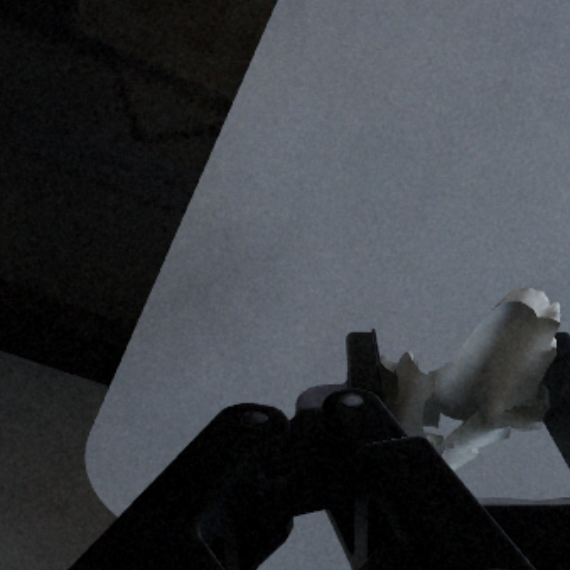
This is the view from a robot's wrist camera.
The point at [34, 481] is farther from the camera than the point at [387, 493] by fifty-six centimetres.
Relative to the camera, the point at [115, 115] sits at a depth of eighty-five centimetres.
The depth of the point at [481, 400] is fifteen centimetres.
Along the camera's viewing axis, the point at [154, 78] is eighty-four centimetres out.
